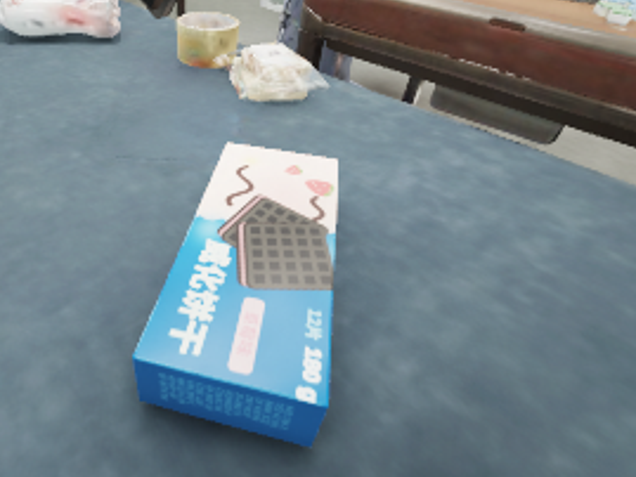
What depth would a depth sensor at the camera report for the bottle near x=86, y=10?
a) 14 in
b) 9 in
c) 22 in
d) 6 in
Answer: c)
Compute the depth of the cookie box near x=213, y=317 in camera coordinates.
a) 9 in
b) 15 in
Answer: a)
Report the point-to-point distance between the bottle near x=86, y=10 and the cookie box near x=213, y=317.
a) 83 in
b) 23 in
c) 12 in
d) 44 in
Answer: b)
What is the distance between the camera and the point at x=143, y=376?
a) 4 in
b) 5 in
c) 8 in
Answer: c)
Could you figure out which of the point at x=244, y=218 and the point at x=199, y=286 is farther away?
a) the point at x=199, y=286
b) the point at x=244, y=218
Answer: b)
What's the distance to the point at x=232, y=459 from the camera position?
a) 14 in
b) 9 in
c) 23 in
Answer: b)
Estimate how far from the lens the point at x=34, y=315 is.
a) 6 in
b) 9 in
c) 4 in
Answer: b)
